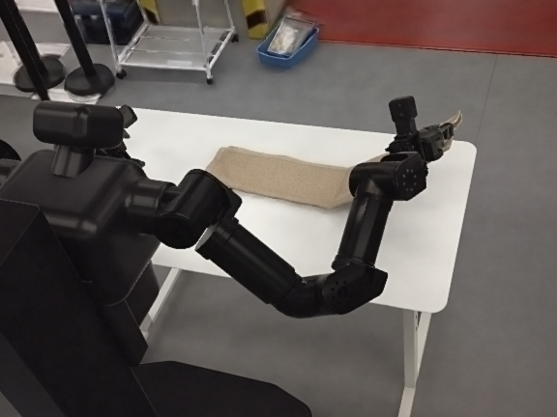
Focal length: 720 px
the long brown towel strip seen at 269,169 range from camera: 2.1 m
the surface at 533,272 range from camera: 2.7 m
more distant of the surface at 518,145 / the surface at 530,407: the surface at 518,145
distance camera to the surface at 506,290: 2.6 m
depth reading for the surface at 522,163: 3.1 m
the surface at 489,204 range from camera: 2.9 m
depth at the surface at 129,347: 1.4 m
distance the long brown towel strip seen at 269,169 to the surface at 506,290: 1.1 m
